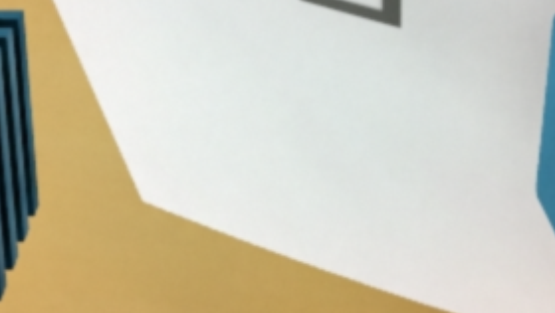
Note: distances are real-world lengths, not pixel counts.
As the crow flies, pixel (94, 151) to pixel (405, 214) is 23.9 in.
From where the picture was taken, pixel (520, 46) is about 3.9 in away.
Looking through the camera, pixel (462, 163) is about 4.9 in away.
The estimated distance from pixel (328, 234) to pixel (520, 46) is 2.4 in.
Seen from the camera, pixel (94, 151) lies at a depth of 28.8 in.
Along the camera's viewing axis, pixel (28, 157) is 3.3 in out.
